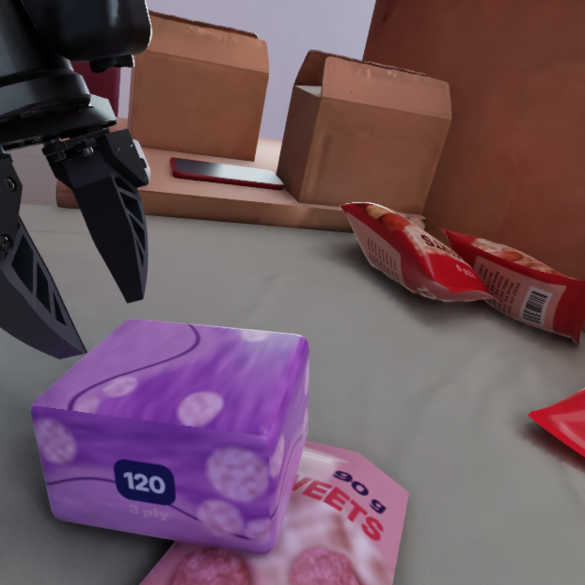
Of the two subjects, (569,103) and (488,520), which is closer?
(488,520)

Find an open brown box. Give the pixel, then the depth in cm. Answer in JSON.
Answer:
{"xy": [206, 113], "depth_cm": 85.2}

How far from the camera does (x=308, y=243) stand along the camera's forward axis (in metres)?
0.71

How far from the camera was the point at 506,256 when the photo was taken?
604 millimetres

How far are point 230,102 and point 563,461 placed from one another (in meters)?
0.69

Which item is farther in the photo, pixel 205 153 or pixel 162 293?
pixel 205 153

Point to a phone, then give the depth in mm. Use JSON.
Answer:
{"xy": [245, 178], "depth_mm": 775}

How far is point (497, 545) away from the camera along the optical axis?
31.8 centimetres

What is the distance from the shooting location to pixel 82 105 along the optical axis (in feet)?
0.83

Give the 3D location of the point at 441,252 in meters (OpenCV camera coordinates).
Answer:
(0.162, -0.044, 0.590)

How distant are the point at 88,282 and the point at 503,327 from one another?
0.43 m

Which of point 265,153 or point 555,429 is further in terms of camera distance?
point 265,153

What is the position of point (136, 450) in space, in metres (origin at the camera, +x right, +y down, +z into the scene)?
(-0.068, 0.069, 0.236)

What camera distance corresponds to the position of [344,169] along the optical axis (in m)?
0.75

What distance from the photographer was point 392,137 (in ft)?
2.45

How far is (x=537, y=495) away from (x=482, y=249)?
0.32 metres

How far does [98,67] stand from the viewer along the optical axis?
21.6 cm

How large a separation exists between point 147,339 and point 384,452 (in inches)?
7.11

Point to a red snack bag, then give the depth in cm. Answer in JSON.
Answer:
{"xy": [388, 233], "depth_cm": 61.7}

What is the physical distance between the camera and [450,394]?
452 millimetres

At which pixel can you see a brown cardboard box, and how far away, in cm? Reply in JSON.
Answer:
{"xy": [334, 118], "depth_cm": 70.6}
